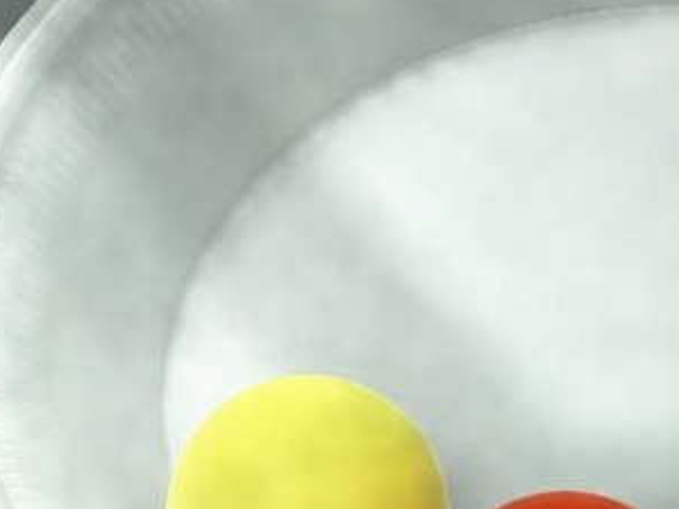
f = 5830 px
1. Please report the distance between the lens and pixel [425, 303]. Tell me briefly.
The camera is separated from pixel [425, 303] by 34.4 inches.
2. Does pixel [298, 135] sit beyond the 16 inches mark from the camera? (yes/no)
yes
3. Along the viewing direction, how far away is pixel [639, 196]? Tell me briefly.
The camera is separated from pixel [639, 196] by 34.9 inches.
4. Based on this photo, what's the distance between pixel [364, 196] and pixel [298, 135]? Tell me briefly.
Pixel [364, 196] and pixel [298, 135] are 0.6 inches apart.
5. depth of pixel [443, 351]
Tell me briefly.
The distance from the camera to pixel [443, 351] is 34.2 inches.
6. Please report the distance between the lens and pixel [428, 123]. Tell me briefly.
Relative to the camera, pixel [428, 123] sits at a depth of 35.4 inches.
